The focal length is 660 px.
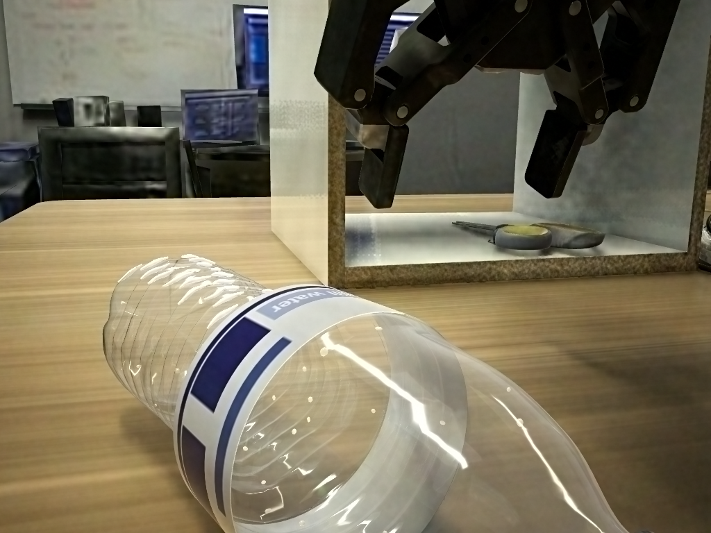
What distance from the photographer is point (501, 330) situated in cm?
37.0

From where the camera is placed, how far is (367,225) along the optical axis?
67.7cm

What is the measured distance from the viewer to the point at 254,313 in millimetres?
158

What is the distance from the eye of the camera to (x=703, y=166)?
521mm

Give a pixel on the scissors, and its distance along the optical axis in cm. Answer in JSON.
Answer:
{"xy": [542, 233], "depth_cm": 51.5}

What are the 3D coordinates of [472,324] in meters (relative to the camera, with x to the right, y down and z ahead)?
(0.068, 0.034, 0.381)

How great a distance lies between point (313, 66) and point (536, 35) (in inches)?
9.83

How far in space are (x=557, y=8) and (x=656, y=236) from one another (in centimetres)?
37.7

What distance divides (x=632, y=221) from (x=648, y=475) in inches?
16.85

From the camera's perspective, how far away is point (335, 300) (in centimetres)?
15.7

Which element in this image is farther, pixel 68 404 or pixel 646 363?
pixel 646 363

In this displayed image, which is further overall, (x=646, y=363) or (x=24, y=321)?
(x=24, y=321)

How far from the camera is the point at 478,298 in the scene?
441 millimetres

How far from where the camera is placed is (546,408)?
0.866 feet

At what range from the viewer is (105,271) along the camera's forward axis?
51.3 centimetres

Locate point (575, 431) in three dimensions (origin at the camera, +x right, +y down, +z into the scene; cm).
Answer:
(8.2, 6.1, 24.4)

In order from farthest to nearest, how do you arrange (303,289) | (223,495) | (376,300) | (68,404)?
(376,300) → (68,404) → (303,289) → (223,495)

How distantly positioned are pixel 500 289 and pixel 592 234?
99 millimetres
